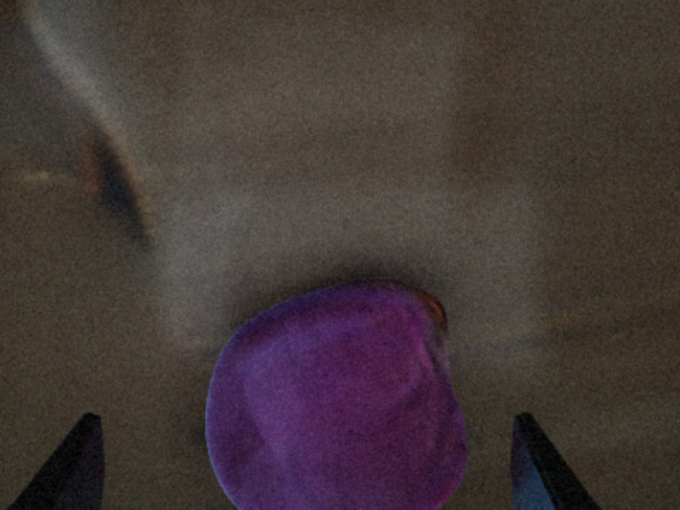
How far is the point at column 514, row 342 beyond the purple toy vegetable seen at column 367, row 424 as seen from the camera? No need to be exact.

0.05 meters.

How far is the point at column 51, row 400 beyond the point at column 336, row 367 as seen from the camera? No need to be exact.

0.05 meters.

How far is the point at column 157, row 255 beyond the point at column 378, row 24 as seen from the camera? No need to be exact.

0.03 meters.

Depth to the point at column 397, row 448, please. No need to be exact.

0.16 meters.

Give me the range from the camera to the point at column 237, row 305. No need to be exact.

0.20 meters.

